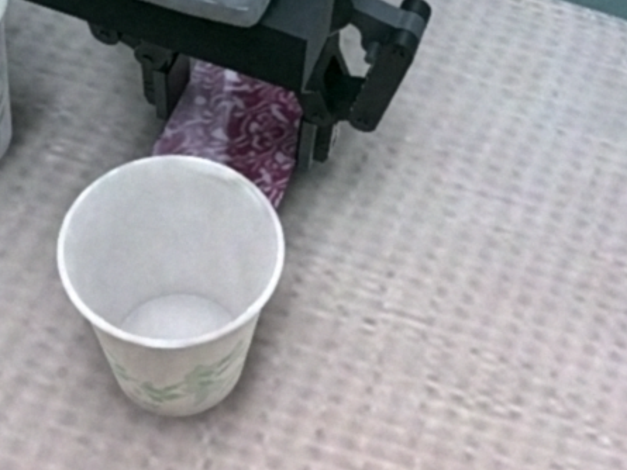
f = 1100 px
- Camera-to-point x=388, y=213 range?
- 48.7 cm
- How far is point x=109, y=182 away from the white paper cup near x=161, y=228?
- 3.9 cm
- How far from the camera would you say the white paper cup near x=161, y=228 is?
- 41.5 cm
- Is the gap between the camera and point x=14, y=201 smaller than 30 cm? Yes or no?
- no
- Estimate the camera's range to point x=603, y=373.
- 45.5 cm
